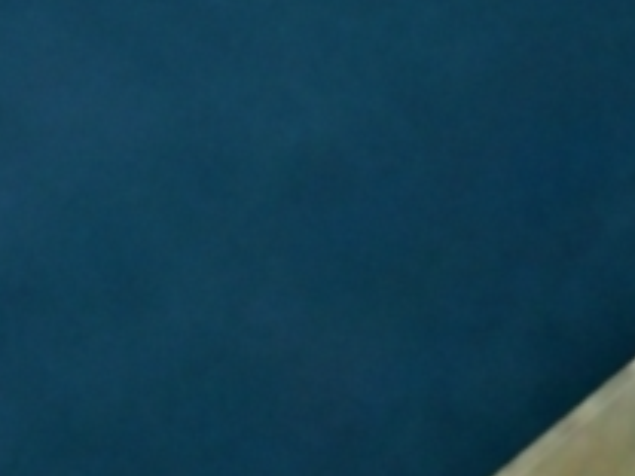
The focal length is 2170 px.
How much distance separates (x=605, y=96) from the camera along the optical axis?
22.4 centimetres

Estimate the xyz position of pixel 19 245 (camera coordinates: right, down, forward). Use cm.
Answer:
(-3.1, 0.1, 22.6)

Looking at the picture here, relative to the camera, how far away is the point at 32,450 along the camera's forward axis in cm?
21.5

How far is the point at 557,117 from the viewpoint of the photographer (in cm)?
22.3

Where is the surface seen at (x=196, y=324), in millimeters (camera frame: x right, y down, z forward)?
(-12, 9, 219)

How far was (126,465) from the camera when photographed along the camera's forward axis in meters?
0.21

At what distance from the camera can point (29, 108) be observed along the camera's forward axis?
0.23 meters

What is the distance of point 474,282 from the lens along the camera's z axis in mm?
216

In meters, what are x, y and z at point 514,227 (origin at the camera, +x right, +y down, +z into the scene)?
(0.020, -0.001, 0.218)

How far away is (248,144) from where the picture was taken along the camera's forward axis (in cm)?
22.7

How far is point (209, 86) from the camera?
0.759 ft

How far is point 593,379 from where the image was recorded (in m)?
0.21
